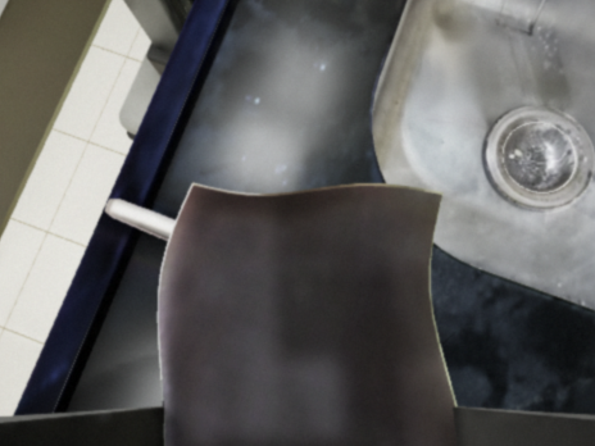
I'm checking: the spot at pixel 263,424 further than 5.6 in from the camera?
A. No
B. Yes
A. No
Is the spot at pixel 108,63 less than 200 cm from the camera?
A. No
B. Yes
B. Yes
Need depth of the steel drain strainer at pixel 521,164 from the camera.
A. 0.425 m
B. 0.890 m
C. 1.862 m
A. 0.425 m
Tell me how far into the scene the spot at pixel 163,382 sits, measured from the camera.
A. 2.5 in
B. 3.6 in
B. 3.6 in
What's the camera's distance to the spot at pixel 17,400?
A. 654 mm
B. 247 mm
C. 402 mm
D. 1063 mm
D. 1063 mm
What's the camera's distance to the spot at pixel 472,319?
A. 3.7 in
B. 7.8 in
B. 7.8 in
